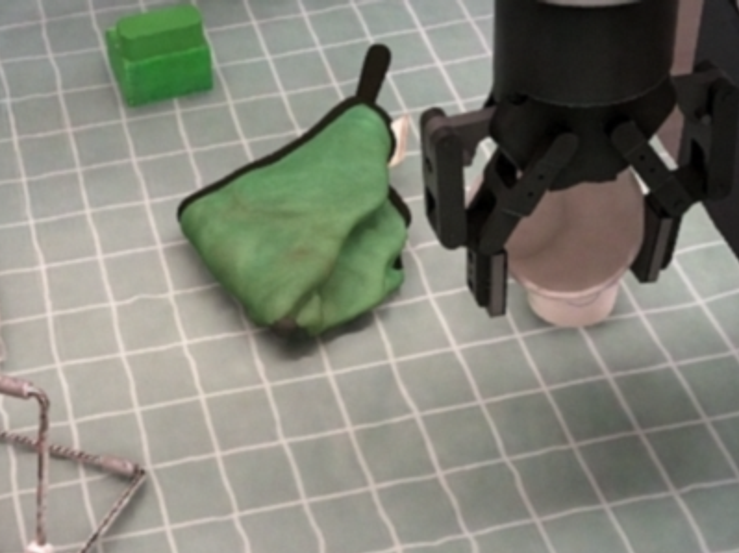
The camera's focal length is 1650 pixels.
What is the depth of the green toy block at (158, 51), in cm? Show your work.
Physical size ≈ 6.4 cm
Opposite edges: (150, 11), (169, 99)
Size in pixels = √((169 − 150)² + (99 − 11)²) = 90 px
Depth = focal length × physical size ÷ size in pixels = 1650 × 6.4 ÷ 90 = 117.3 cm
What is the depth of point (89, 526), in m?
0.915
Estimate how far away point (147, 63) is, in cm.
117.0
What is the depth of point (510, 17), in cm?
67.0
